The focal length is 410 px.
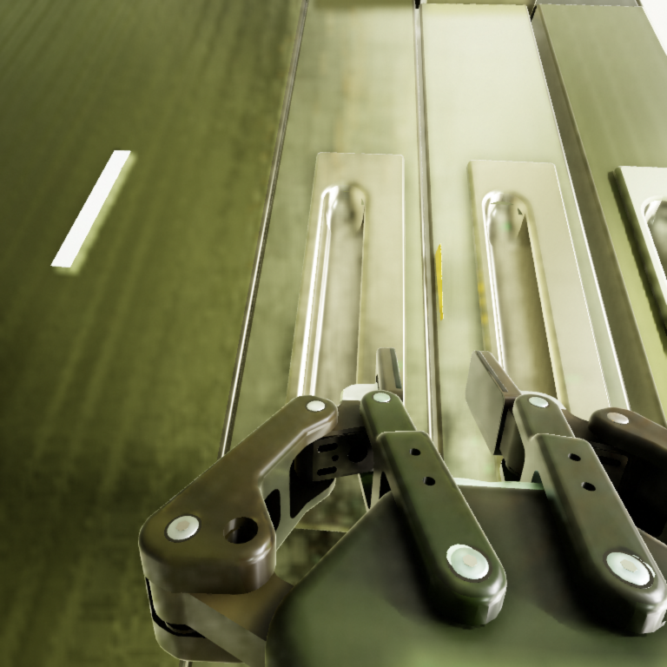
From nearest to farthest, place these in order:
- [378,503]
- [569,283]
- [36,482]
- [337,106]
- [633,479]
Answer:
[378,503] → [633,479] → [36,482] → [569,283] → [337,106]

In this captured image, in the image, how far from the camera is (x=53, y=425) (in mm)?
179

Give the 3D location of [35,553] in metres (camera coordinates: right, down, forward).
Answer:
(-0.113, 0.084, 0.157)

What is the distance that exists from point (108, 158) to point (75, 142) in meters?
0.03

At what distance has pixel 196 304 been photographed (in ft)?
0.67

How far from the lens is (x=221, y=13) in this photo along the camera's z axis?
0.33 meters

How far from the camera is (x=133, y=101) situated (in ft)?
0.91

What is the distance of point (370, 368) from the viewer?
18.4cm

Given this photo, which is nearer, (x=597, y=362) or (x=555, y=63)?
(x=597, y=362)

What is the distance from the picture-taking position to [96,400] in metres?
0.18

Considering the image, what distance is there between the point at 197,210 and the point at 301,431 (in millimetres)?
175

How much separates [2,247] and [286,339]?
167 mm

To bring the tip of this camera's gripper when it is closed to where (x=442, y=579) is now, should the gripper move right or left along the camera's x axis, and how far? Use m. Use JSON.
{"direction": "left", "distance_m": 0.021}

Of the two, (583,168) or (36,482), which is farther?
(583,168)

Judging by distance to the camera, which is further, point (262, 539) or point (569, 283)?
point (569, 283)

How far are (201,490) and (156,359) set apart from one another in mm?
126

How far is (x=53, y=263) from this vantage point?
0.22m

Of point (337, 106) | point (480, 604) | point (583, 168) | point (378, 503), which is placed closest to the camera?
point (480, 604)

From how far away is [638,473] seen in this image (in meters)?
0.11

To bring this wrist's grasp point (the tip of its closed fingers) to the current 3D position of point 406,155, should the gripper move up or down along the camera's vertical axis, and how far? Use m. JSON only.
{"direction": "up", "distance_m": 0.122}

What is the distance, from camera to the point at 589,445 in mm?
92

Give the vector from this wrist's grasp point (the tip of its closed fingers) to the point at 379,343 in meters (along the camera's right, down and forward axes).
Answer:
(-0.016, -0.010, 0.026)

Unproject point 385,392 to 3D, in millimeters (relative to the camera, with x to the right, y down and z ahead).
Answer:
(15, 17, 120)

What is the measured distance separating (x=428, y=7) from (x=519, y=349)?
0.968 feet

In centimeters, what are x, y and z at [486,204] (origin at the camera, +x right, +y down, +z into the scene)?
(8.6, -7.3, 23.3)

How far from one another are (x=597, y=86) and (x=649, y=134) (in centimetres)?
5.2

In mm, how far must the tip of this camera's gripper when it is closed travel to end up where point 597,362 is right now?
84
